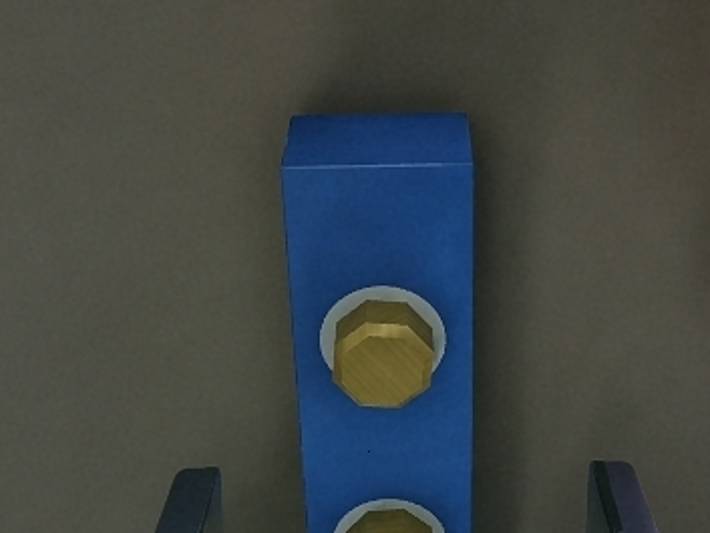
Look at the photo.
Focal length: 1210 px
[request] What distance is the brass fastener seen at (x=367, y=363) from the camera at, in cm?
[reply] 19.3 centimetres or so.
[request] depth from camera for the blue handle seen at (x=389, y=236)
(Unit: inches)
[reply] That's 7.6 inches.
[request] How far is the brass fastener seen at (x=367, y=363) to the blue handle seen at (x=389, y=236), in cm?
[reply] About 2.1 centimetres apart.
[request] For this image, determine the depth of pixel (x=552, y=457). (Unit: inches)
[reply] Somewhere near 9.5 inches.
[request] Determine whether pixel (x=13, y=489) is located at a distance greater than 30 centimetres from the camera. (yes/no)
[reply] No
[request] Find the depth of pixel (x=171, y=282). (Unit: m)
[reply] I'd say 0.225 metres.
